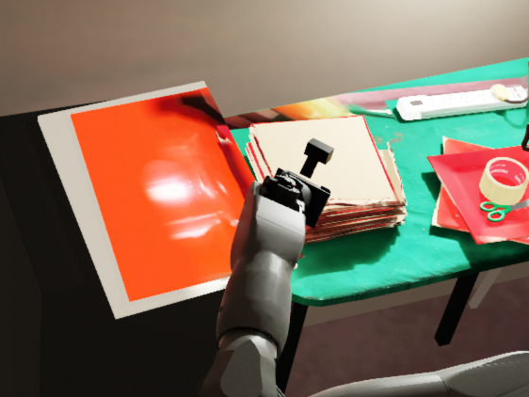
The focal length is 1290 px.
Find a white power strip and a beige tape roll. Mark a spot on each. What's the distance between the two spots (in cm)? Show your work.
White power strip: at (436, 105), depth ≈ 276.5 cm
Beige tape roll: at (512, 168), depth ≈ 263.7 cm
Offset across the image ≈ 20.1 cm
Depth offset = 276.5 − 263.7 = 12.8 cm
Total distance = √(offset across the image² + depth offset²) = √(20.1² + 12.8²) = 23.8 cm
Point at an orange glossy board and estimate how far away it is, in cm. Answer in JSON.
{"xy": [152, 189], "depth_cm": 245.6}
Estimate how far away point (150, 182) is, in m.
2.468
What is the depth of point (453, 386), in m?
1.794
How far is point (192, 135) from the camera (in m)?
2.567
